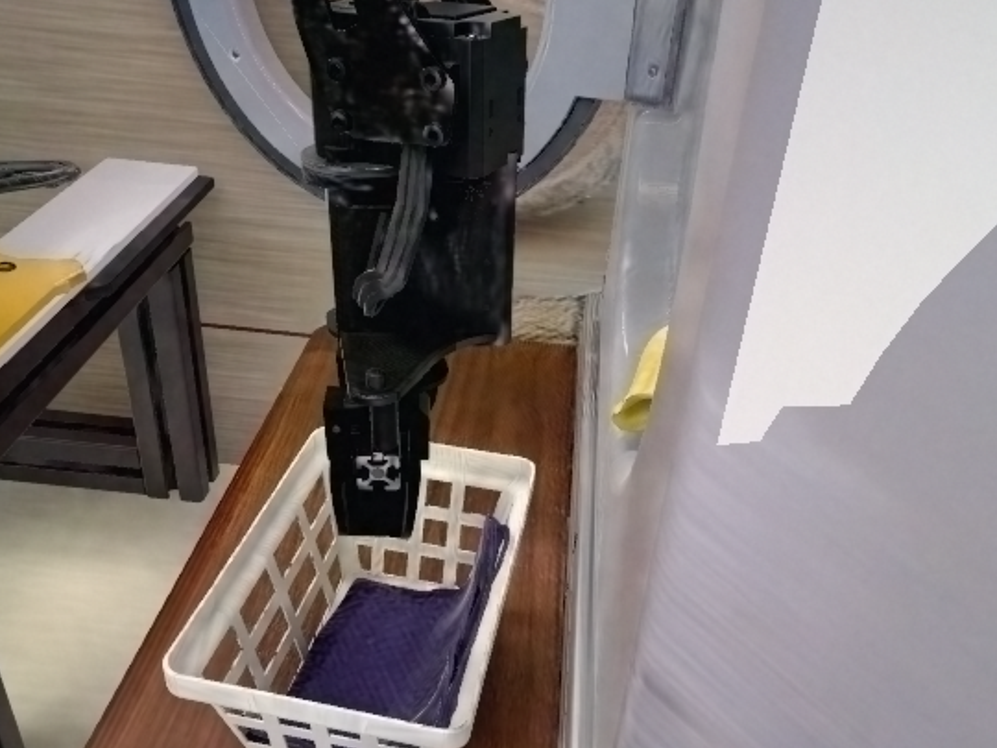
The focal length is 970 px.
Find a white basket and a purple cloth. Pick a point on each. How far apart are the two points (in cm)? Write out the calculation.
White basket: at (178, 671), depth ≈ 31.4 cm
Purple cloth: at (390, 636), depth ≈ 39.9 cm
Difference across the image ≈ 5.6 cm
Depth difference = 39.9 − 31.4 = 8.5 cm
Total distance = √(difference across the image² + depth difference²) = √(5.6² + 8.5²) = 10.2 cm
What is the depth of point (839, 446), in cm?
19.4
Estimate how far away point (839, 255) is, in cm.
17.1
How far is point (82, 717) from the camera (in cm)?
52.2
